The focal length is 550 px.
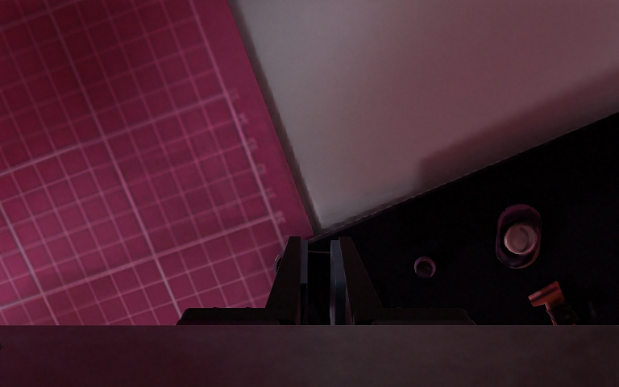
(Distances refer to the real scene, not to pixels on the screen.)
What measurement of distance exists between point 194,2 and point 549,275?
0.566 feet

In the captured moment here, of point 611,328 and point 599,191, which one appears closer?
point 611,328

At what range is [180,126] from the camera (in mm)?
212

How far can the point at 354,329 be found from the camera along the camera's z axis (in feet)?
0.378

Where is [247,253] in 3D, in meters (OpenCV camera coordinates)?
(-0.025, 0.024, 0.222)

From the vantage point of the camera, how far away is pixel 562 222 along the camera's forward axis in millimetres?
215

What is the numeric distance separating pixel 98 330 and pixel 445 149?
14.5cm

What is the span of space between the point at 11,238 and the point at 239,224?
0.093m

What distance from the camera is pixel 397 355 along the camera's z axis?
105 millimetres

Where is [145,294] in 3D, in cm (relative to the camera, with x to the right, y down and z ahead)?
(-6.7, 4.2, 22.7)

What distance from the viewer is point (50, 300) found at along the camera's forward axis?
0.228 m

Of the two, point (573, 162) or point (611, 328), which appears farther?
point (573, 162)

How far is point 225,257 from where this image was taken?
223 millimetres

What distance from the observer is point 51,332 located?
0.114 meters

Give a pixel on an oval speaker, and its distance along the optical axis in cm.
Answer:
(514, 218), 21.0 cm

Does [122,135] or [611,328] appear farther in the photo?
[122,135]

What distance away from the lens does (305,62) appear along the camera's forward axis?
20.7 centimetres

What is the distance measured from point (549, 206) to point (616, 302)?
0.050 meters
